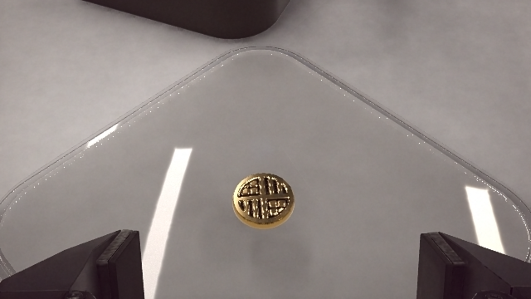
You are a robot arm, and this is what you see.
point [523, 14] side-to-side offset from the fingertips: right 22 cm
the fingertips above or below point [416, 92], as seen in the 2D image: below
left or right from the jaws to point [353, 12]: right
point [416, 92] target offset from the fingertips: right 11 cm, then up 3 cm, then forward 23 cm
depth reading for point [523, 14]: 43 cm
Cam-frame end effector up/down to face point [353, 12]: up
